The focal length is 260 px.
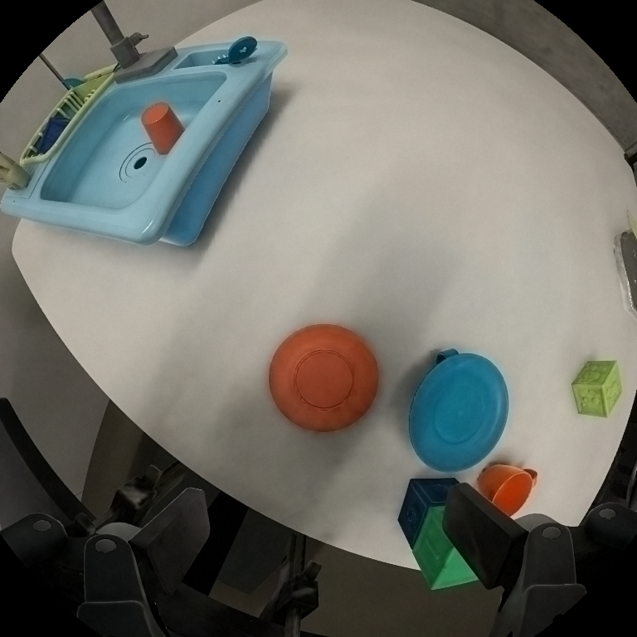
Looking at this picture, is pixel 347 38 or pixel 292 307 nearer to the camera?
pixel 292 307

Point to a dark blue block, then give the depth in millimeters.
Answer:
(415, 505), 191 millimeters

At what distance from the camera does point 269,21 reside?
1.000ft

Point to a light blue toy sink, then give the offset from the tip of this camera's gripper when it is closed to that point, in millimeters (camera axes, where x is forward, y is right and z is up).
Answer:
(99, 173), offset (129, -273, 248)

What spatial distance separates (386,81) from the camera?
275mm

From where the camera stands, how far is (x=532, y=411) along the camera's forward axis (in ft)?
0.740

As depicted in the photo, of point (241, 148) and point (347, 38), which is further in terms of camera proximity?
point (347, 38)

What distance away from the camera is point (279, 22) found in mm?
303

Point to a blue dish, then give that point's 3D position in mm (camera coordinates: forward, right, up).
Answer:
(465, 404), at (184, 119, -69)

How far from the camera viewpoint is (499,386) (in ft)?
0.602

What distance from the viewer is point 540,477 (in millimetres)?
215

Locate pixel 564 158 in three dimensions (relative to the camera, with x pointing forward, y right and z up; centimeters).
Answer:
(27.1, 45.5, 29.7)

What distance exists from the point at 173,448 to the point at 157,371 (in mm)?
82

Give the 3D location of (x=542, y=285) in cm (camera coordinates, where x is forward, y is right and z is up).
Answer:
(24.2, 27.6, 4.0)

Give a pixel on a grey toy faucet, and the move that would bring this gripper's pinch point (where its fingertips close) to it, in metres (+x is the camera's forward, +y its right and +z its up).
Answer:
(159, 63), offset (0.075, -0.182, 0.357)

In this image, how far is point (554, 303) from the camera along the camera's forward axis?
240 millimetres

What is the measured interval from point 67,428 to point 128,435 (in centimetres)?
27.8

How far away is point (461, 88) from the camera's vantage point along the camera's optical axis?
11.00 inches

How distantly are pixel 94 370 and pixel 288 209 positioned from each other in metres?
0.287

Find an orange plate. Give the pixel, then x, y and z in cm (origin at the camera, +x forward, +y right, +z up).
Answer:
[326, 391], at (22.0, 0.7, -6.3)

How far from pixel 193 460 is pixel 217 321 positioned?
0.475ft

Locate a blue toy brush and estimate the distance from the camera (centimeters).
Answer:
[249,41], 13.7 centimeters
